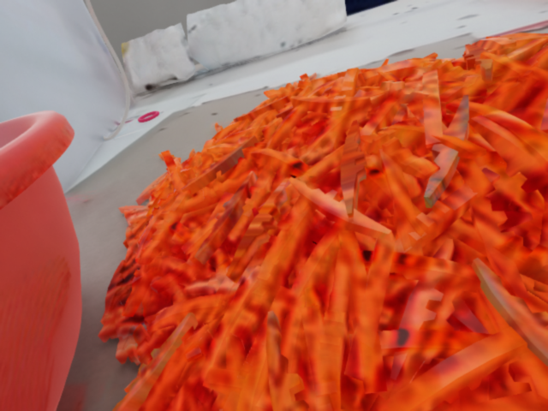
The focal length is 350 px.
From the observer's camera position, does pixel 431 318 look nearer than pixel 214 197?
Yes

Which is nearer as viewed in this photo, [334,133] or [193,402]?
[193,402]

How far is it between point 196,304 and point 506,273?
4.10 inches

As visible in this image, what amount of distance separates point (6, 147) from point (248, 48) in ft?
2.581

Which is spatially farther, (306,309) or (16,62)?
(16,62)

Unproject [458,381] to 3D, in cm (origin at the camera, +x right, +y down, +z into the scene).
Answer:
(4.6, 4.4, 8.7)

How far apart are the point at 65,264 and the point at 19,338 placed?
3.6 cm

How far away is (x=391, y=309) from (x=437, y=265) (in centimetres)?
2.0

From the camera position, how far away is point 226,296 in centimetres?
13.5

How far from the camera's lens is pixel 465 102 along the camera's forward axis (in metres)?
0.124

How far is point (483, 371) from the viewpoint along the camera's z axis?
88mm

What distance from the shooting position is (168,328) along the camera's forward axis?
16.1 centimetres

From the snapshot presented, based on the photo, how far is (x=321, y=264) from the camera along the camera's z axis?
0.117 m

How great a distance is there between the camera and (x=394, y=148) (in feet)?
0.410

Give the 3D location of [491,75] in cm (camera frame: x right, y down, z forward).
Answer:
(8.0, -4.8, 13.0)

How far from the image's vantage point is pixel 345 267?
4.18 inches

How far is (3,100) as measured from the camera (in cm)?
36.0
